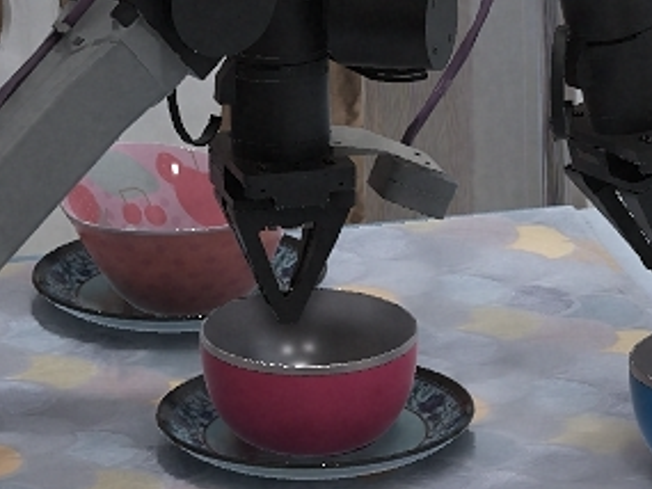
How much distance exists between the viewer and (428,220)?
339.0cm

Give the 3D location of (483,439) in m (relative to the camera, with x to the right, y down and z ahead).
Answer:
(0.089, 0.111, 3.031)

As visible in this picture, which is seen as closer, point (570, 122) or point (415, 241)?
point (570, 122)

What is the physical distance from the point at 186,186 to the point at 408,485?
0.401m

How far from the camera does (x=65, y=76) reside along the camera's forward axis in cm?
275.5

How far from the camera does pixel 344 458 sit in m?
2.996

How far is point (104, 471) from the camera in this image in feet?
9.834

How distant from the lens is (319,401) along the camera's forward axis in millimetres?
2960

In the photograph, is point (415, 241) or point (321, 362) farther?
point (415, 241)

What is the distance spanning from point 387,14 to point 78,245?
1.373 ft

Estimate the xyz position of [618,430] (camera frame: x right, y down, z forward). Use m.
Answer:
(0.166, 0.106, 3.040)

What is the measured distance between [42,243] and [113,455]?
73.1 centimetres

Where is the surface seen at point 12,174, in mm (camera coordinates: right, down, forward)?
(-161, -36, 2750)

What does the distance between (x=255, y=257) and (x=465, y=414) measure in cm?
15.0

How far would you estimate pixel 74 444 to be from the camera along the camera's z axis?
304.0cm

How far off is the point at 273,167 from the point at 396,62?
0.093 meters

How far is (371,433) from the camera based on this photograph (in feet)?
9.809

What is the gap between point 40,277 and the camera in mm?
3261

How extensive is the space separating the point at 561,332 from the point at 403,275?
5.68 inches

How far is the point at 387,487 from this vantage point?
116.66 inches
